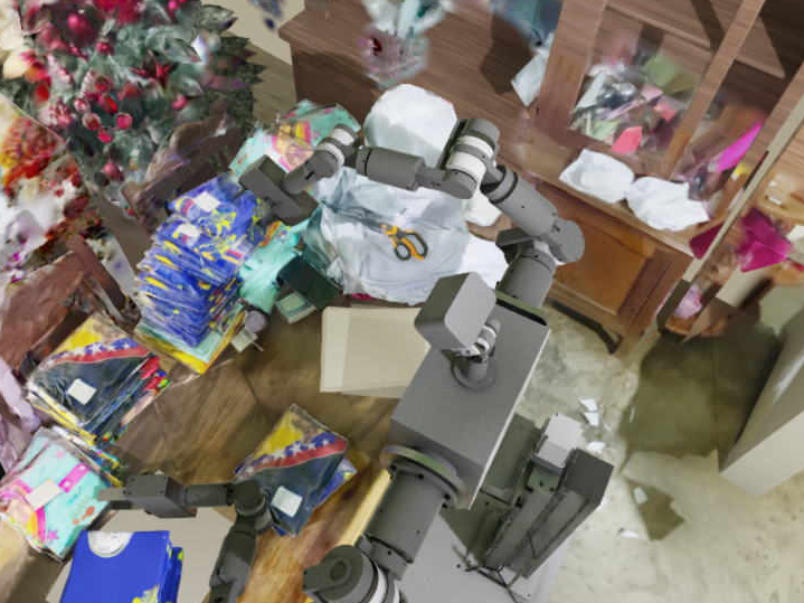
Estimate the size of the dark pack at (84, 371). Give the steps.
Actual span ≈ 20.1 cm
Edge pixels: (56, 401), (123, 331)
Apparent span = √((123 − 56)² + (401 − 331)²) = 97 px
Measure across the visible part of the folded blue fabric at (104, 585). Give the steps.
Actual span ≈ 17.1 cm
Edge pixels: (68, 578), (156, 595)
Apparent span = √((156 − 68)² + (595 − 578)²) = 90 px
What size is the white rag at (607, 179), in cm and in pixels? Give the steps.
Actual span ≈ 19.1 cm
Edge pixels: (572, 162), (629, 190)
Apparent span = √((629 − 572)² + (190 − 162)²) = 64 px
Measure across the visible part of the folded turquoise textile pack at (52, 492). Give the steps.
Actual span ≈ 19.0 cm
Edge pixels: (21, 468), (90, 523)
Apparent span = √((90 − 21)² + (523 − 468)²) = 88 px
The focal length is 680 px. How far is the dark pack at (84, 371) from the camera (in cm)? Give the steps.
Distance from the camera = focal length × actual span / apparent span = 680 × 20.1 / 97 = 140.9 cm
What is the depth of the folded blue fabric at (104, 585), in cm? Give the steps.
Distance from the camera = focal length × actual span / apparent span = 680 × 17.1 / 90 = 129.2 cm
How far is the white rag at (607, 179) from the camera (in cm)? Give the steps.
Distance from the camera = focal length × actual span / apparent span = 680 × 19.1 / 64 = 202.9 cm
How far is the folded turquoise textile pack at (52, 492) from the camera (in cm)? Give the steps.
Distance from the camera = focal length × actual span / apparent span = 680 × 19.0 / 88 = 146.8 cm
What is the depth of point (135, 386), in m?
1.542
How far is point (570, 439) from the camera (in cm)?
116.1
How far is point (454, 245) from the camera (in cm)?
175.0
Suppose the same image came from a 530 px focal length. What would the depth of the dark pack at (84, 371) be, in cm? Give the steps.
Distance from the camera = focal length × actual span / apparent span = 530 × 20.1 / 97 = 109.8 cm
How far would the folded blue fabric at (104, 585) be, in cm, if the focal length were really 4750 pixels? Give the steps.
Distance from the camera = focal length × actual span / apparent span = 4750 × 17.1 / 90 = 902.5 cm
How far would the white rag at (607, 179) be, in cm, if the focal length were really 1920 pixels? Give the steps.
Distance from the camera = focal length × actual span / apparent span = 1920 × 19.1 / 64 = 573.0 cm
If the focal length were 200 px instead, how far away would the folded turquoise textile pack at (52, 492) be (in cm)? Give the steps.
Distance from the camera = focal length × actual span / apparent span = 200 × 19.0 / 88 = 43.2 cm
